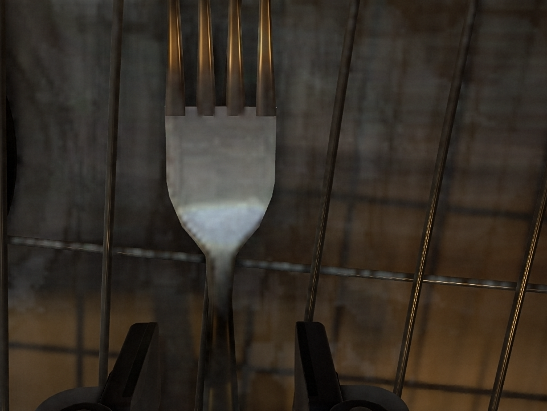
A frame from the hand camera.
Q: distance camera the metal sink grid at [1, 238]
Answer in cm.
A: 15.1 cm
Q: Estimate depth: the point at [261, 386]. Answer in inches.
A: 8.0 in
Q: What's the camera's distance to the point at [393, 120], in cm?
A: 18.2 cm
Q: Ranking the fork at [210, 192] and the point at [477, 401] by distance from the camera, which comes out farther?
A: The point at [477, 401]
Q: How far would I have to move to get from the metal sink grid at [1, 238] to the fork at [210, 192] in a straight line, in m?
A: 0.055 m
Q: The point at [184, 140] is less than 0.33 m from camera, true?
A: Yes
